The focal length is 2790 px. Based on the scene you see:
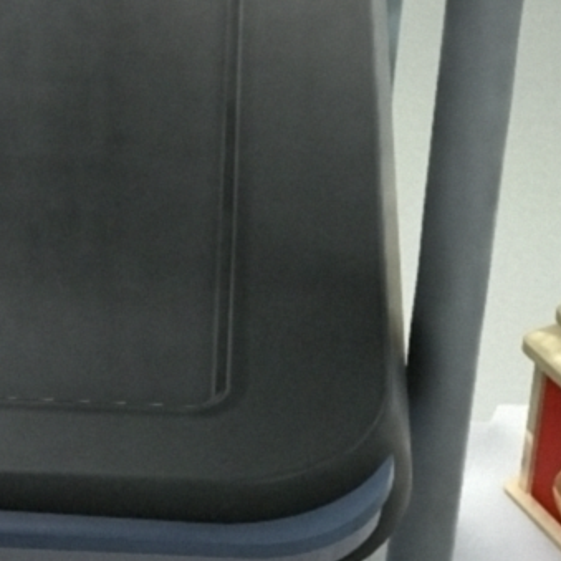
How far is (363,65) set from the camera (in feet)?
3.755

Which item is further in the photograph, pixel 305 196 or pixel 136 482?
pixel 305 196

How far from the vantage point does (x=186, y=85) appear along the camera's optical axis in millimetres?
1132

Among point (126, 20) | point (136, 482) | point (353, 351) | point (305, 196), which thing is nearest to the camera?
point (136, 482)

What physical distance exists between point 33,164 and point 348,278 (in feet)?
0.461

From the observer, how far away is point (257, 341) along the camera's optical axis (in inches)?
38.73

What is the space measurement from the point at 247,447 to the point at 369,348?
73 mm

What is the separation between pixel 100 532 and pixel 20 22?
1.049 ft

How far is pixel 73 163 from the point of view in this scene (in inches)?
42.50

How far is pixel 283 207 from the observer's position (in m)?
1.055

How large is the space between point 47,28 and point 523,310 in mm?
2119

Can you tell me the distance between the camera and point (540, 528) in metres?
1.685

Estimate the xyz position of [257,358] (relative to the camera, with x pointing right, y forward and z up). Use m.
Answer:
(-0.008, 0.976, -0.027)

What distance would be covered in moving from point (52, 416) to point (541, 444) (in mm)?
771

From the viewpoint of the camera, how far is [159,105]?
1.118m

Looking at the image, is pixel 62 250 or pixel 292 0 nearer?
pixel 62 250

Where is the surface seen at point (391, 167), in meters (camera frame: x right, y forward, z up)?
(0.045, 1.126, 0.045)

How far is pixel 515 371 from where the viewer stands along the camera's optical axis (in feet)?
10.334

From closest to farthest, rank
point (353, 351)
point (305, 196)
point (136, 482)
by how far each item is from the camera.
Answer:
point (136, 482) < point (353, 351) < point (305, 196)

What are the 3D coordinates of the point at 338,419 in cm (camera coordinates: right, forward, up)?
(2.0, 95.0, -4.7)

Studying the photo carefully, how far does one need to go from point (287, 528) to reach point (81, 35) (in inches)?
12.30

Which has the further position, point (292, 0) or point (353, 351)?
point (292, 0)

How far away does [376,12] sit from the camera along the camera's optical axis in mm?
1196
